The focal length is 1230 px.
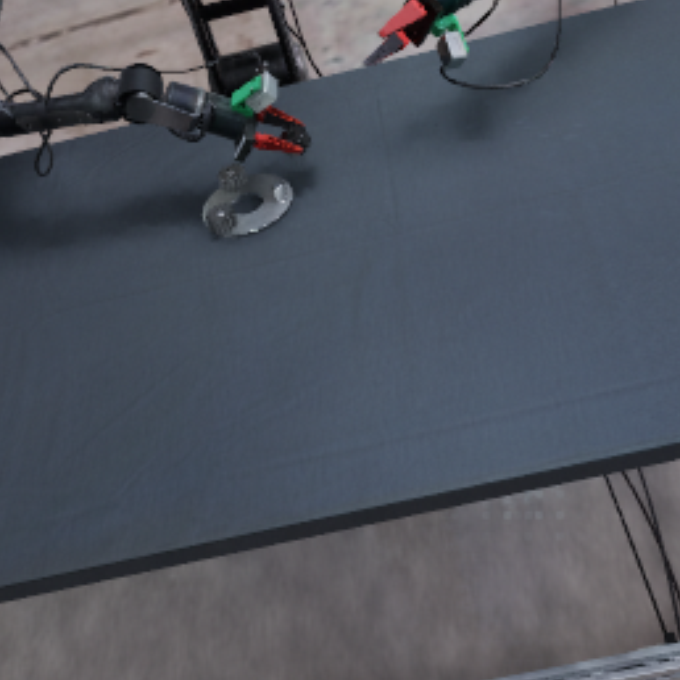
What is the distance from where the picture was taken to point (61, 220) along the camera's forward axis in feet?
6.254

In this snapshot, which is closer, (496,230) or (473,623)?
(496,230)

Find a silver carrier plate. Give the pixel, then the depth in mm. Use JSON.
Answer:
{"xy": [251, 225], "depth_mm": 1767}

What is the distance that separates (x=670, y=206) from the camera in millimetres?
1591

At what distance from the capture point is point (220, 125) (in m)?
1.703

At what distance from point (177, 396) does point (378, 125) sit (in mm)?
569

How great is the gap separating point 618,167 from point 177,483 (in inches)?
28.61

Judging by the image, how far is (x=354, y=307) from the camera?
160.7 cm

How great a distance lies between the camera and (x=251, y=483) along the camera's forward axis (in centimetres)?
144.3

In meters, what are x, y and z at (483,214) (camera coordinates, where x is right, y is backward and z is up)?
(0.196, -1.671, 0.171)

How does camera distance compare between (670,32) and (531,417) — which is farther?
(670,32)

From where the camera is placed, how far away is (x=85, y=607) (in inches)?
99.36

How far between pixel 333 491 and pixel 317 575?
1071 mm

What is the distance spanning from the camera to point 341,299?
162.3 centimetres

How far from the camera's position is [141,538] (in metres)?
1.427

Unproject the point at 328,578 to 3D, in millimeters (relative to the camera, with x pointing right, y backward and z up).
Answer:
(-23, -2427, -455)

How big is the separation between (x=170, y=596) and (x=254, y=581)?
173 millimetres

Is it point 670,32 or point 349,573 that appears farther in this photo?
point 349,573
